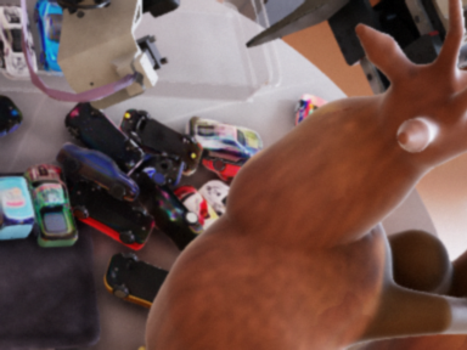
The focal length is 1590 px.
### The overturned toy car at (103, 207) — real length?
(A) 1.2 centimetres (B) 6.8 centimetres (C) 2.1 centimetres (D) 3.8 centimetres
B

### The reddish-brown statue at (297, 280) and the navy toy car at (67, 154): which is further from the camera?
(A) the navy toy car (B) the reddish-brown statue
A

